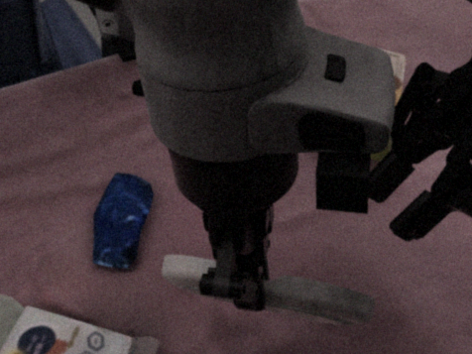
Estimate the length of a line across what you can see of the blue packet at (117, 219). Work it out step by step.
Actual size ≈ 5.3 cm
Edge pixels: (94, 213), (142, 227)
Size in pixels = √((142 - 94)² + (227 - 213)²) = 50 px
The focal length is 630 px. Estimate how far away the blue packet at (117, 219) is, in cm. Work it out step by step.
Depth = focal length × actual size / size in pixels = 630 × 5.3 / 50 = 66.8 cm
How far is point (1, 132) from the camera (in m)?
0.747
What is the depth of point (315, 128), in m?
0.304
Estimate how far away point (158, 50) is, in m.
0.295
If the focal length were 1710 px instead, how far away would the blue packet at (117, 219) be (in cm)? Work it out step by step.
Depth = focal length × actual size / size in pixels = 1710 × 5.3 / 50 = 181.3 cm
